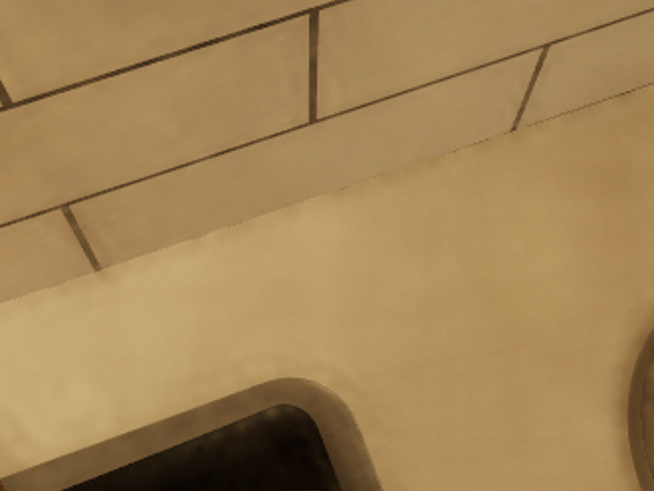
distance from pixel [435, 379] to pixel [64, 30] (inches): 4.3
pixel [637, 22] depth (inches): 8.2
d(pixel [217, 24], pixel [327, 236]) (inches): 3.1
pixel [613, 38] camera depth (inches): 8.3
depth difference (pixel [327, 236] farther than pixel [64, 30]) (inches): 3.3
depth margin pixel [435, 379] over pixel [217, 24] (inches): 2.3
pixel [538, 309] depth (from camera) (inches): 8.7
